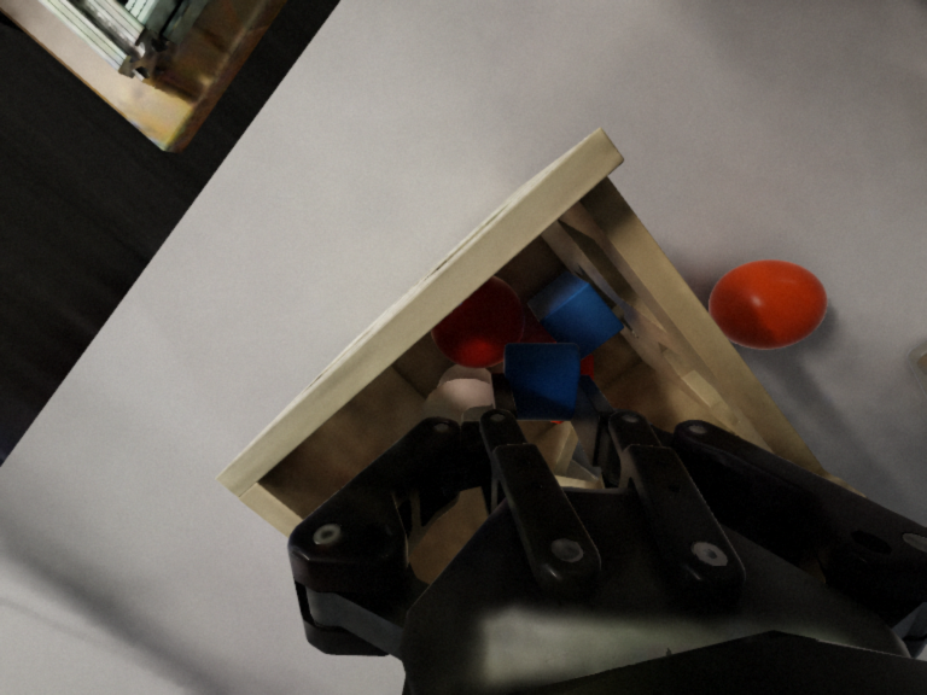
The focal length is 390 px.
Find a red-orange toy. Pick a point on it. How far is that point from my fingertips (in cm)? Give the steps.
Where the fingertips would meet: pixel (538, 396), depth ~ 17.1 cm
Red-orange toy: pixel (782, 304), depth ~ 19.7 cm
Ahead = object depth - fingertip depth = 19.7 - 17.1 = 2.6 cm
Right of the fingertips ~ 13.0 cm
Down from the fingertips ~ -4.3 cm
Distance = sqrt(ahead**2 + right**2 + down**2) = sqrt(2.6**2 + 13.0**2 + (-4.3)**2) = 13.9 cm
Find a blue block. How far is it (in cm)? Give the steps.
Position in the image: (542, 374)
Edges: (541, 342), (541, 421)
Apparent size = 421 - 342 = 79 px
Real size ~ 3.4 cm
Depth = focal length * real size / apparent size = 390 * 3.4 / 79 = 16.8 cm
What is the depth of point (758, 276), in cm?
20.5
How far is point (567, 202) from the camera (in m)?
0.089
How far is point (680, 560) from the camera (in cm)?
6.9
